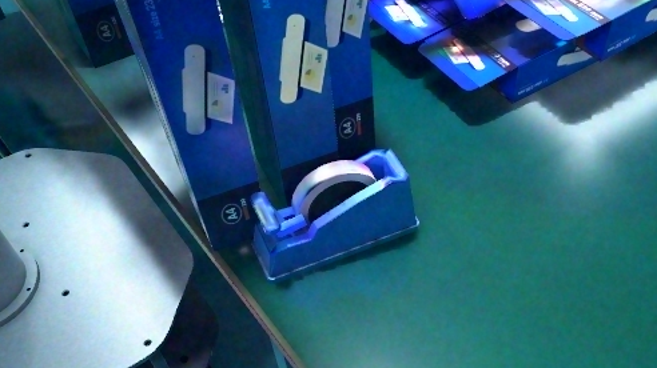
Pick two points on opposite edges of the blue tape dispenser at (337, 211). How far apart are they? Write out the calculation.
Actual size ≈ 20.2 cm
Endpoints: (251, 243), (410, 185)
Apparent size = √((410 - 251)² + (243 - 185)²) = 169 px
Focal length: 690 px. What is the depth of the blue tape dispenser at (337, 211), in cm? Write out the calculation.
Depth = focal length · actual size / apparent size = 690 · 20.2 / 169 = 82.5 cm
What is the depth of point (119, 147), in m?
1.890
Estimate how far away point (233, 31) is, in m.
0.736
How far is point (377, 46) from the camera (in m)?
1.084
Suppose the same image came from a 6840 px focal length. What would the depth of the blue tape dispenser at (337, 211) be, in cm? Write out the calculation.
Depth = focal length · actual size / apparent size = 6840 · 20.2 / 169 = 817.6 cm
